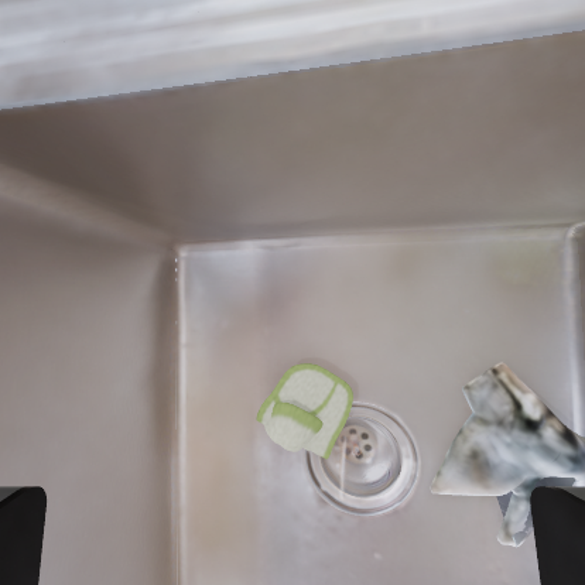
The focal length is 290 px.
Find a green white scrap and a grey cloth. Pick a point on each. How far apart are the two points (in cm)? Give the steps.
Green white scrap: pixel (312, 416), depth ~ 28.2 cm
Grey cloth: pixel (503, 417), depth ~ 26.4 cm
Gap in the image plane ~ 17.3 cm
Depth gap = 28.2 - 26.4 = 1.8 cm
Distance = sqrt(gap in the image plane**2 + depth gap**2) = sqrt(17.3**2 + 1.8**2) = 17.4 cm
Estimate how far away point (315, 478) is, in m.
0.32
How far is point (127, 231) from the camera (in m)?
0.23
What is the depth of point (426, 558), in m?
0.29
